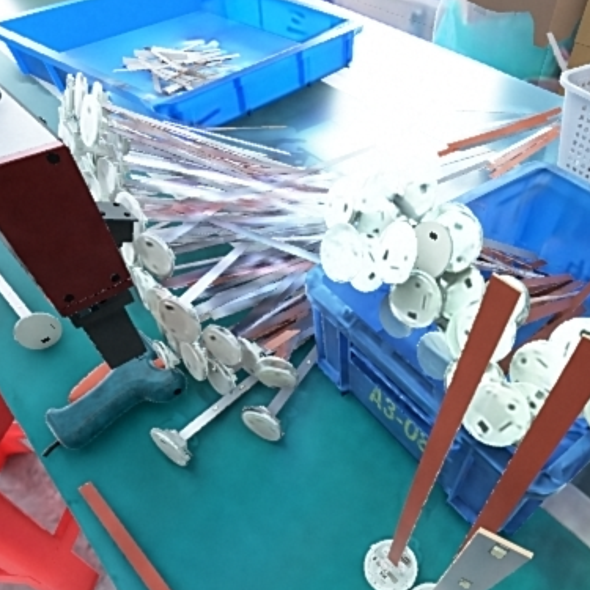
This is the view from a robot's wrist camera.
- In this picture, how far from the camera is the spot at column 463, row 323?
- About 28.6 centimeters
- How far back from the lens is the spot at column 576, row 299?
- About 44.7 centimeters
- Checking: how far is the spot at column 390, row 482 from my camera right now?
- About 36.6 centimeters
